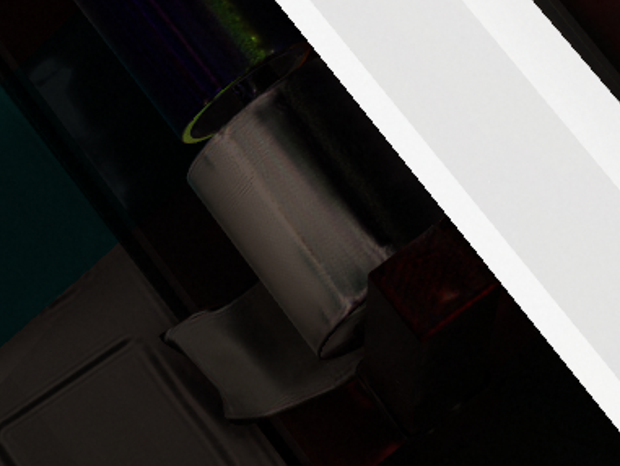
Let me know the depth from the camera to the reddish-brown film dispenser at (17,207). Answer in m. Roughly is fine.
Looks like 2.4 m.

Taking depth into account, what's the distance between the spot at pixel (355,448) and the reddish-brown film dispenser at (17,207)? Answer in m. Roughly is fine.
Around 0.3 m, point to point.

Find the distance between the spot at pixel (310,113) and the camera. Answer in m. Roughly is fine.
Close to 2.2 m.

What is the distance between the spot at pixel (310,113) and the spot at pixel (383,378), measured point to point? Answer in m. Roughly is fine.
About 0.2 m, straight-line.

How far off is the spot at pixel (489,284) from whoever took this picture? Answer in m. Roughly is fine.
I'd say 2.1 m.

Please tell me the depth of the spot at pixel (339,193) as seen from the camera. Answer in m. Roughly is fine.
Depth: 2.2 m.

